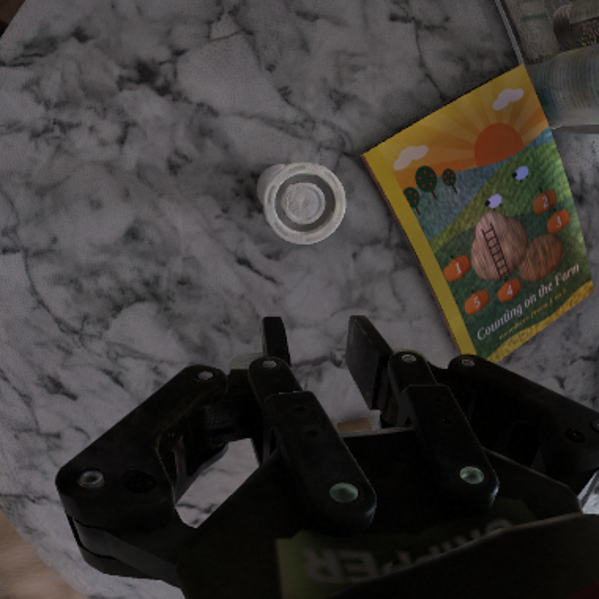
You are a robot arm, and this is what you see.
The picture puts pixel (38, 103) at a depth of 0.205 m.
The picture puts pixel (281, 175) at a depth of 0.163 m.
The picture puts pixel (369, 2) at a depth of 0.218 m.
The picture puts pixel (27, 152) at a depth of 0.214 m.
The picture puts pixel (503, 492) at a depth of 0.075 m.
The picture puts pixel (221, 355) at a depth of 0.279 m.
